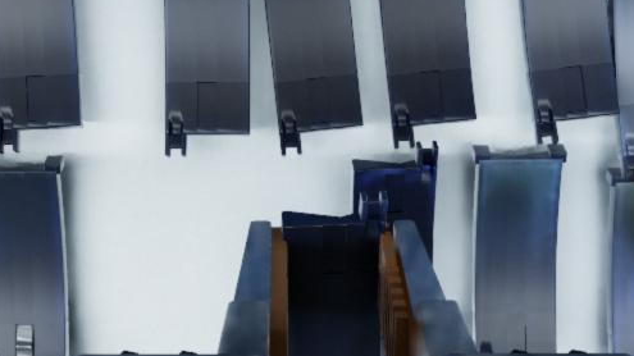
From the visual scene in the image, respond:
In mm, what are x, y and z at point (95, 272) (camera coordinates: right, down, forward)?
(-54, 23, 275)

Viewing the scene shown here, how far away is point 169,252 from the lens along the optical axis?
10.80 inches

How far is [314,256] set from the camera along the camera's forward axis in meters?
0.215

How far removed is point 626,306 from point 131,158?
0.124 metres

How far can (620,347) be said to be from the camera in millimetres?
276

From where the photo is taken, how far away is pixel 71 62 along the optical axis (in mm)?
256

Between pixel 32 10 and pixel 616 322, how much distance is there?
156 millimetres

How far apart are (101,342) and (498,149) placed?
0.353 feet

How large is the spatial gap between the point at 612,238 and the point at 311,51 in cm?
8.5

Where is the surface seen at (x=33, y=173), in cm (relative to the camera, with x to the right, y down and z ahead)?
(-6.6, -0.1, 26.0)

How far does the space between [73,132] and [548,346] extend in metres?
0.124

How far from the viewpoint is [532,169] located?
0.264m

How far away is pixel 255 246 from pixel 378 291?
2.7 cm

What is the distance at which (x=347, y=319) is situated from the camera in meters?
0.223

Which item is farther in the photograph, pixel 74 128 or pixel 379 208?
pixel 74 128

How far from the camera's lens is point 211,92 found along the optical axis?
25.8cm

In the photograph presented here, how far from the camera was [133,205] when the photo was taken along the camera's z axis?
27.1cm

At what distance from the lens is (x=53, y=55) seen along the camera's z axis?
255 millimetres

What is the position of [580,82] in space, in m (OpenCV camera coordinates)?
(0.060, -0.022, 0.261)
